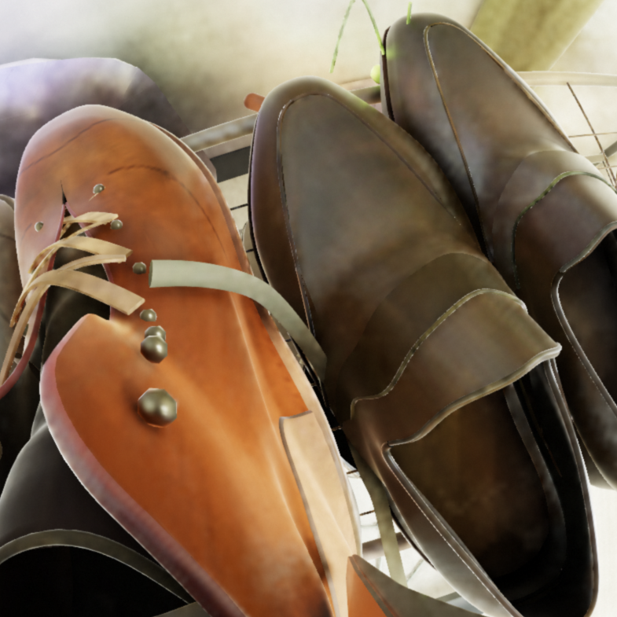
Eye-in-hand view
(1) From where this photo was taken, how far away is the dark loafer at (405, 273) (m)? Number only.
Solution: 0.152
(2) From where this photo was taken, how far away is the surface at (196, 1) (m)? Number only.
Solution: 0.351
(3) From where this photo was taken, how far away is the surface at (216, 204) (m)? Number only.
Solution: 0.177
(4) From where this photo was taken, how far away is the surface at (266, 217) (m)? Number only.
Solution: 0.193
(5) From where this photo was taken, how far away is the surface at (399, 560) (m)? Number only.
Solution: 0.164
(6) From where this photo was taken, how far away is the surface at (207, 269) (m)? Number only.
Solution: 0.114
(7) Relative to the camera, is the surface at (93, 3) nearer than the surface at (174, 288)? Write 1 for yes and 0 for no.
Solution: 0
